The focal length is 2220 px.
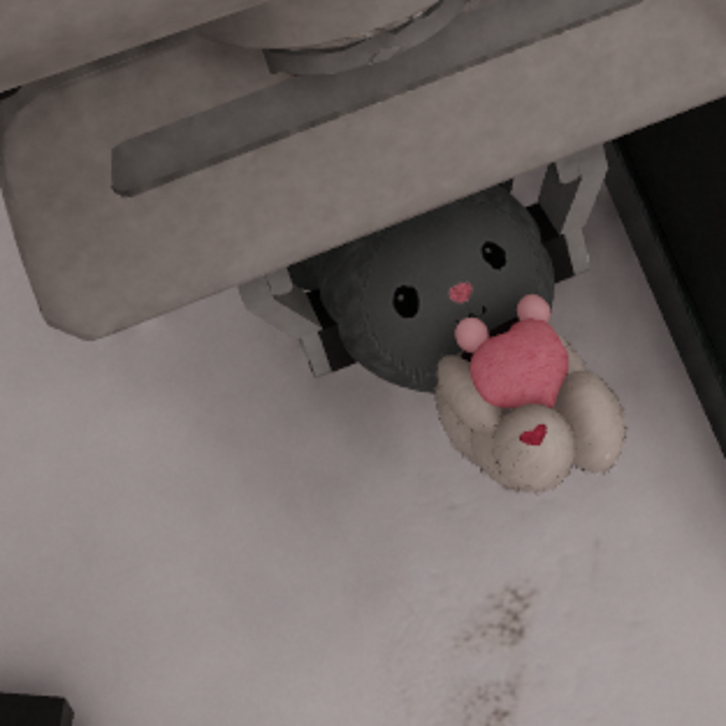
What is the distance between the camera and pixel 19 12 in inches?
15.18

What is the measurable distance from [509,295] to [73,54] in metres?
0.209

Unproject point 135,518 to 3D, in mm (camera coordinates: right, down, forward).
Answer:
(-66, 45, 650)

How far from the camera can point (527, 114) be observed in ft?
1.851

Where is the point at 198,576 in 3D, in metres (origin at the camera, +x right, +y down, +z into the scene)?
(-0.047, 0.061, 0.642)

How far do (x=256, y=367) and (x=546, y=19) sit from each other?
0.164 meters

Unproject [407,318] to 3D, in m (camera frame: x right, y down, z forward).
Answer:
(0.012, -0.012, 0.585)

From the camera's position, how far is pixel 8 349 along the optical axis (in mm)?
674

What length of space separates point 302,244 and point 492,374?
5.9 centimetres

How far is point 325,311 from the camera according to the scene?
23.79 inches

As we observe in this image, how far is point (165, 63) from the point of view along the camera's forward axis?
0.528 meters

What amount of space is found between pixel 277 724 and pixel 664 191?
0.659 ft

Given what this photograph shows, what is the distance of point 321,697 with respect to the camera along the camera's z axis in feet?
2.053

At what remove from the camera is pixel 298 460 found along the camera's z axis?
25.76 inches

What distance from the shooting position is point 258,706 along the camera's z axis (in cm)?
62.6

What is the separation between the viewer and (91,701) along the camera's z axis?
62.9 cm
